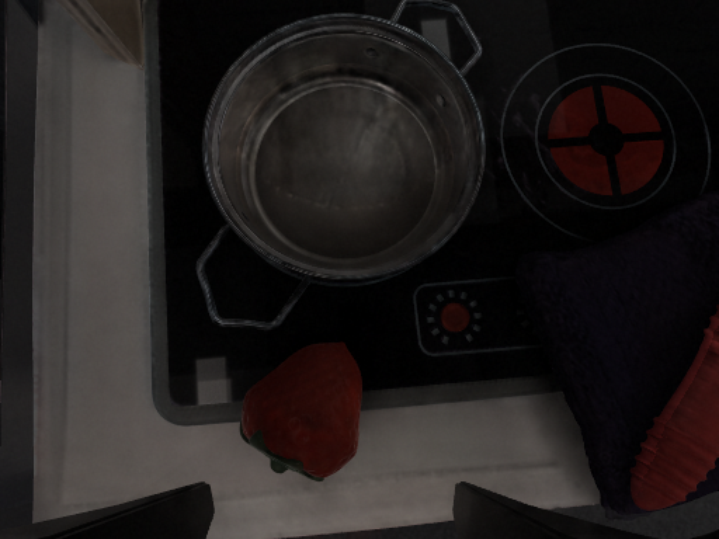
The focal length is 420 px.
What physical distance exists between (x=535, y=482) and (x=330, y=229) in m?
0.130

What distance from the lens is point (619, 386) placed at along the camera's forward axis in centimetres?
16.0

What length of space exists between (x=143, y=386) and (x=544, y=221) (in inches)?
7.03

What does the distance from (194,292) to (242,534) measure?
9.6cm

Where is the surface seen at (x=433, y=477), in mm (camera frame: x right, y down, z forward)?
(29, 83, 168)

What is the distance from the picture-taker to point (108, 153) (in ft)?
0.603

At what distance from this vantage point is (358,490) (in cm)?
16.7

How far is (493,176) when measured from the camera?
18.1cm

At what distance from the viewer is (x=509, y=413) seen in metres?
0.172

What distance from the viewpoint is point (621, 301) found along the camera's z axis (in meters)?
0.164

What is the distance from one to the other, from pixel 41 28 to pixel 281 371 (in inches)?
7.51

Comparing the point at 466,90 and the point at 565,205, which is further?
the point at 565,205

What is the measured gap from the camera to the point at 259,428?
0.132m

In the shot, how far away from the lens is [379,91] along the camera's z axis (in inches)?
7.23

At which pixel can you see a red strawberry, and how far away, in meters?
[316,379], 0.138 meters

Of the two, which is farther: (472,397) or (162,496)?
(472,397)

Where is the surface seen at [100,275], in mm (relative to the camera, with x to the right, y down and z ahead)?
(-108, 3, 177)

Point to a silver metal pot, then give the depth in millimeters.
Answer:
(377, 107), 183 millimeters

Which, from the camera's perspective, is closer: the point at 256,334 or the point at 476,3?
the point at 256,334
